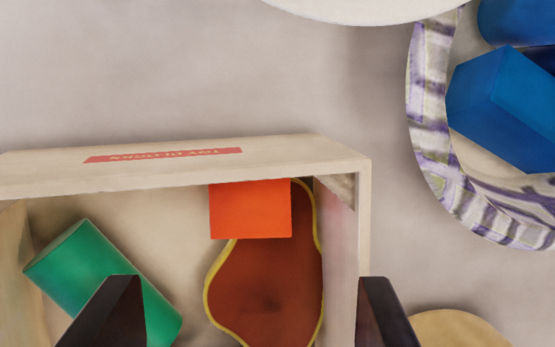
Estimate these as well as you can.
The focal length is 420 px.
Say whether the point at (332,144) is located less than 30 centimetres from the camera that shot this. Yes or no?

yes

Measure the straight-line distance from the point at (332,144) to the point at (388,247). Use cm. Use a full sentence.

The actual distance between the point at (332,144) and the point at (388,247) is close to 7.9 centimetres.

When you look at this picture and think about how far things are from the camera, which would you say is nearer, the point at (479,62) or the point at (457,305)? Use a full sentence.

In the comparison between the point at (479,62) and the point at (457,305), the closer to the camera is the point at (479,62).

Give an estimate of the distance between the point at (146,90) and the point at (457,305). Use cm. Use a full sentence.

The point at (457,305) lies at a distance from the point at (146,90) of about 19.3 centimetres.

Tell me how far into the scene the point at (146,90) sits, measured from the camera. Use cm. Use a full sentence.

From the lens, the point at (146,90) is about 17.5 centimetres away.

